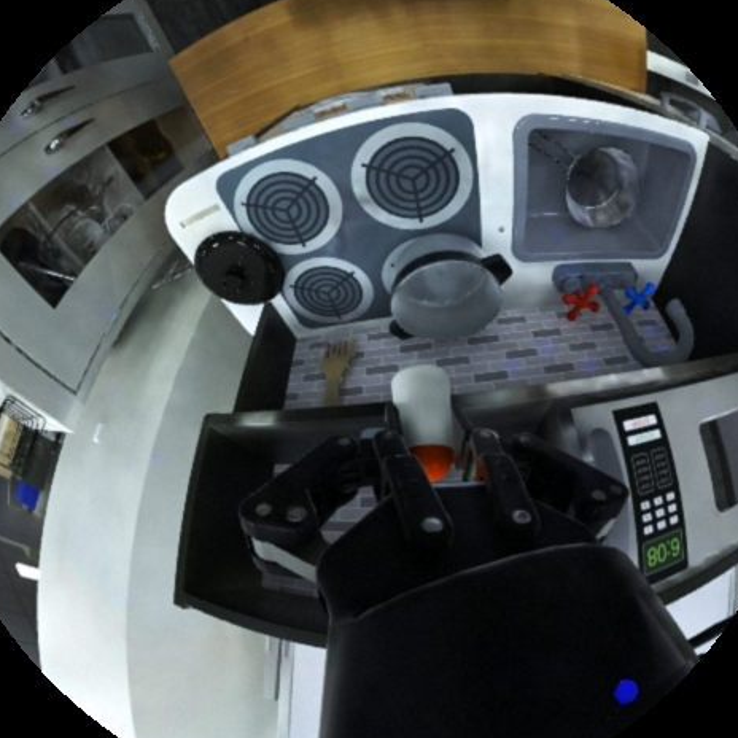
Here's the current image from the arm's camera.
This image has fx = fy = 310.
Q1. What distance is there between the black pot lid seen at column 256, row 264 and the wooden spatula seen at column 333, row 392?
(A) 184mm
(B) 113mm
A1. (A) 184mm

Q2. What distance is the wooden spatula seen at column 333, row 392 from the camera at?
(A) 241mm
(B) 387mm
A2. (B) 387mm

Q3. Compute the depth of the silver metal container seen at column 613, row 193 in camera coordinates.
(A) 134mm
(B) 66mm
(C) 551mm
(D) 272mm
A3. (D) 272mm

Q4. Measure how much further back the grey open pot seen at column 457, row 295 is relative to the surface at column 637, row 458.
(A) 372mm
(B) 136mm
(C) 82mm
(D) 225mm
A4. (D) 225mm

Q5. How far away from the viewer does the black pot lid seen at column 256, row 264 sit?
(A) 325mm
(B) 1340mm
(C) 2721mm
(D) 660mm
A5. (A) 325mm

